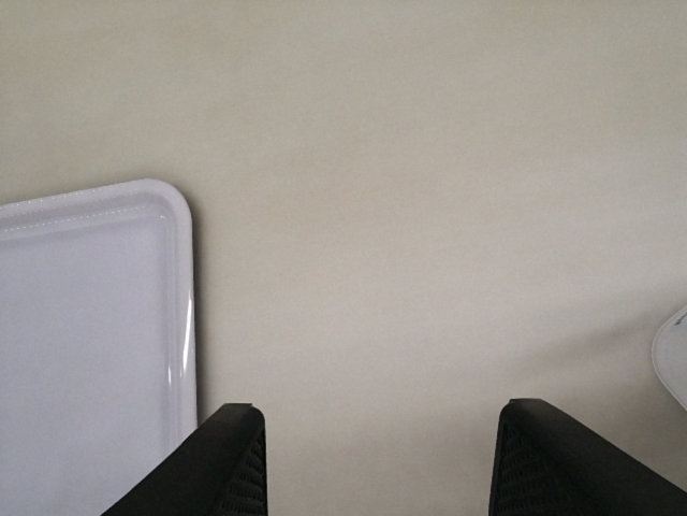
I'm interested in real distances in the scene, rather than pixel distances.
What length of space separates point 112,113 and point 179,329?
15.4cm

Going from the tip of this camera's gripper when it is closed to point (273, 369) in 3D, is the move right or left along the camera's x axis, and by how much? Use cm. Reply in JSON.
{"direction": "left", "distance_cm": 4.2}

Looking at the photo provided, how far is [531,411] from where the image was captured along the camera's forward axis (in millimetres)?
64

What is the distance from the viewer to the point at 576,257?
0.241 m

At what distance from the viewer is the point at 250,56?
0.304 meters

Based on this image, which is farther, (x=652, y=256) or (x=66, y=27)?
(x=66, y=27)

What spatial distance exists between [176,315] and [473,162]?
0.591ft

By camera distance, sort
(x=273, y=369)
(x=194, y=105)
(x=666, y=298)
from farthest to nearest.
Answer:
(x=194, y=105) → (x=273, y=369) → (x=666, y=298)

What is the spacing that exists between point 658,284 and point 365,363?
0.468 ft

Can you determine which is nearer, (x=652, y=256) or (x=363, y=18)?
(x=652, y=256)

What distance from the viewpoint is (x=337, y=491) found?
247 mm

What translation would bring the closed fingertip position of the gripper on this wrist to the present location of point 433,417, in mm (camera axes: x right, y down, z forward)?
(39, 48, 170)

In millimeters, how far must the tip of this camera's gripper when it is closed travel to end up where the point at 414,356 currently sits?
181

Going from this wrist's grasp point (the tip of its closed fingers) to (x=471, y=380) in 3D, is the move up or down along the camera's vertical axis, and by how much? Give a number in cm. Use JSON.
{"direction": "down", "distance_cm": 3.0}

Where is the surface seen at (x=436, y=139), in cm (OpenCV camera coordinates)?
(5.0, -6.4, 26.8)

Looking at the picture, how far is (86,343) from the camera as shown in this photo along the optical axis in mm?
292

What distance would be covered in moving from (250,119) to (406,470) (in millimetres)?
211

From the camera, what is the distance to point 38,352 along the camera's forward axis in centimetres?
29.9

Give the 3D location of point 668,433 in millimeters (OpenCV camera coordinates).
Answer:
(142, 77, 219)

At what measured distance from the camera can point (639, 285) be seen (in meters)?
0.232

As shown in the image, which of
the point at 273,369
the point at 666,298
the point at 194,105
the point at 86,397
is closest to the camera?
the point at 666,298

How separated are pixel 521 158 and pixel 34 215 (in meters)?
0.288

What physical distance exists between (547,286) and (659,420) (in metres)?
0.074

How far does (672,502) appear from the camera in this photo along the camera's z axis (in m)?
0.044

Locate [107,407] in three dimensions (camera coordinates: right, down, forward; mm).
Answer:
(-133, 84, 281)

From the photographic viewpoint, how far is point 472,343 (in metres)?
0.245

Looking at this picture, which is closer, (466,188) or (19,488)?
(466,188)
